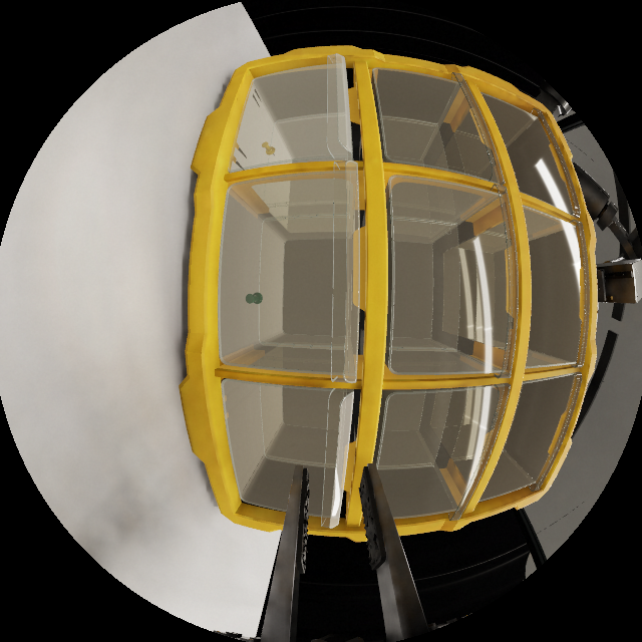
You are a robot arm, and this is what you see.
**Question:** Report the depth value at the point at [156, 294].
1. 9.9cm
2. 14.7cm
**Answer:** 1.

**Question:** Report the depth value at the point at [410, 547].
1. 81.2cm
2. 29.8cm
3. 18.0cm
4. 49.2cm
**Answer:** 1.

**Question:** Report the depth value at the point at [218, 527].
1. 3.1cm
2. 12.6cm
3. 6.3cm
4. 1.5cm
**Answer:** 2.

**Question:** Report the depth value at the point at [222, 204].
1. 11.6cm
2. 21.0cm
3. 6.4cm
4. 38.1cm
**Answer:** 1.

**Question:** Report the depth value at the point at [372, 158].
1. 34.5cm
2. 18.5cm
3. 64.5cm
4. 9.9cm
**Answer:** 4.

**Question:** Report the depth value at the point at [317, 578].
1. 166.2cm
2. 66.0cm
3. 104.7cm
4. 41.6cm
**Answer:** 2.

